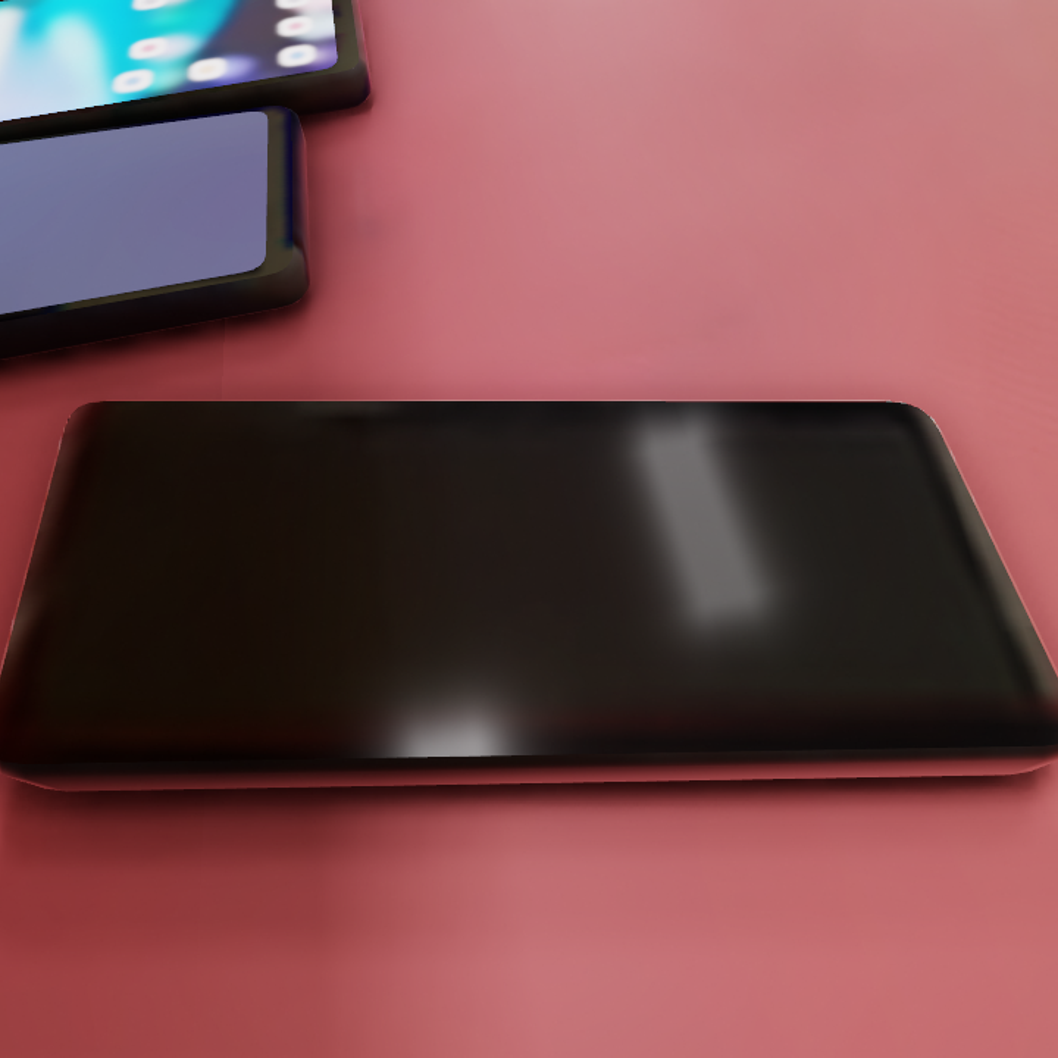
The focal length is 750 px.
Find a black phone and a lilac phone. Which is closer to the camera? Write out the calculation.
Black phone: pixel (529, 601), depth ≈ 11.9 cm
Lilac phone: pixel (106, 238), depth ≈ 17.3 cm
Compare the depths: 11.9 < 17.3
Closer: black phone
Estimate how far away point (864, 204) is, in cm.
18.6
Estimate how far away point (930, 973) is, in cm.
10.5
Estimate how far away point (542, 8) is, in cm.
23.8
